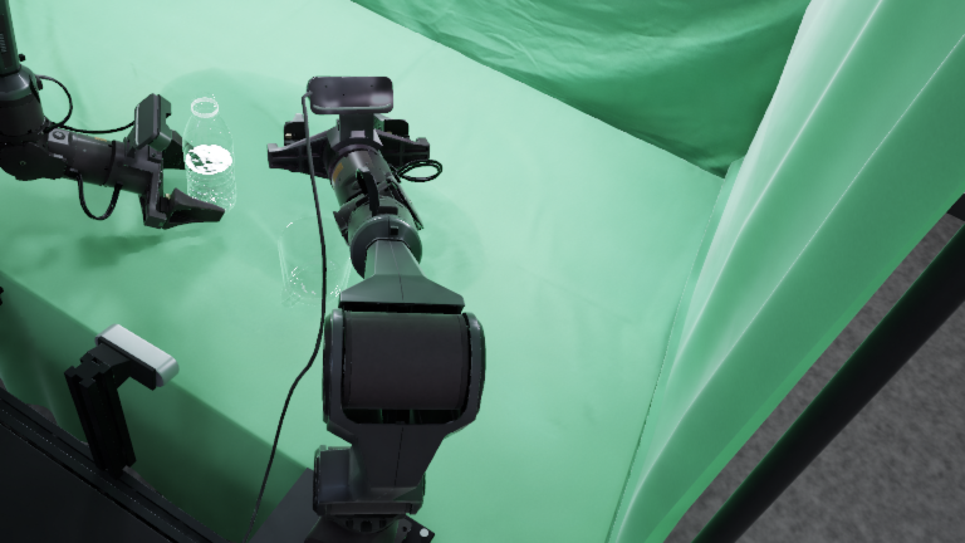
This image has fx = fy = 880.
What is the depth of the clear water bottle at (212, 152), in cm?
103.8
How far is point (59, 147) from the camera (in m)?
1.012
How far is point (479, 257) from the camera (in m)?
1.174
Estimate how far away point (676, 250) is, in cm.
124.5
